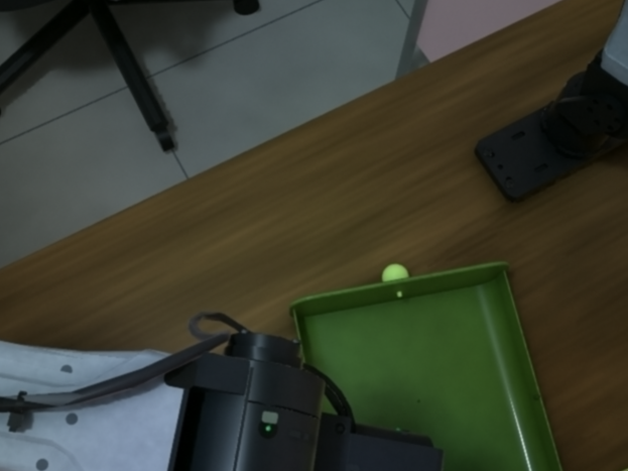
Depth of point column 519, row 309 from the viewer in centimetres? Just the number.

74.0

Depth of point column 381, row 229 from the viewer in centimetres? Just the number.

76.2

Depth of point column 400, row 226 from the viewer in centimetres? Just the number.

76.4

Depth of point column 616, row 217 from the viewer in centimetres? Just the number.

77.6

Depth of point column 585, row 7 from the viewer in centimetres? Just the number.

86.0

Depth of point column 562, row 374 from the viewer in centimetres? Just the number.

72.0

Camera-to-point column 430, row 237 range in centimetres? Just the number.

76.1

